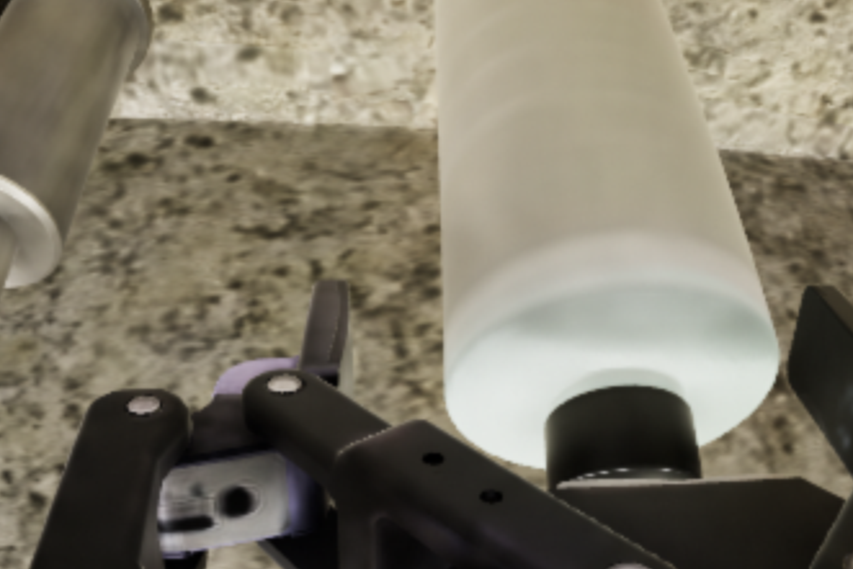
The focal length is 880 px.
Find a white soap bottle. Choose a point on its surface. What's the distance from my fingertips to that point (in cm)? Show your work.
Where the fingertips would meet: at (572, 298), depth ≈ 17.4 cm
White soap bottle: at (591, 168), depth ≈ 14.8 cm
Ahead = object depth - fingertip depth = 14.8 - 17.4 = -2.6 cm
Right of the fingertips ≈ -0.2 cm
Down from the fingertips ≈ -2.3 cm
Distance = sqrt(ahead^2 + right^2 + down^2) = sqrt((-2.6)^2 + (-0.2)^2 + (-2.3)^2) = 3.5 cm
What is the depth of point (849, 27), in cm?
28.8
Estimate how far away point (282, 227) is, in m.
0.297
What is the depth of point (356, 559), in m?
0.100
